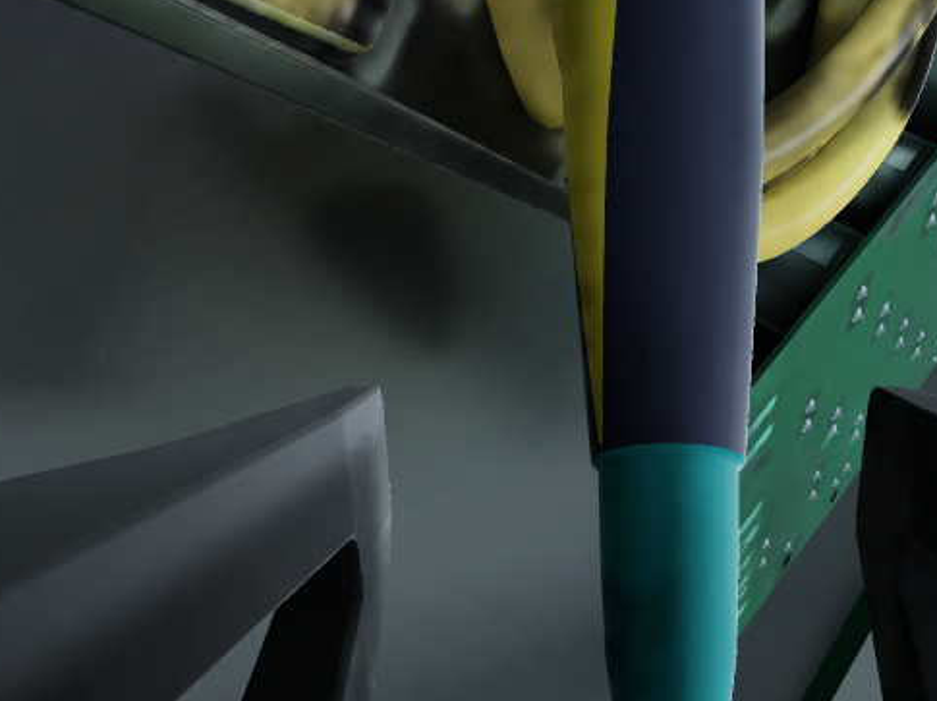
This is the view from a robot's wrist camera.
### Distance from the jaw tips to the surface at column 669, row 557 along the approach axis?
1 centimeter

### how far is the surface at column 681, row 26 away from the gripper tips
5 centimeters

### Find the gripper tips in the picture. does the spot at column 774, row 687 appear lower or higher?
lower

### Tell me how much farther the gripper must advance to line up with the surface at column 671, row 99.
4 centimeters

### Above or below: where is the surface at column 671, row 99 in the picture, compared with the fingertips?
above

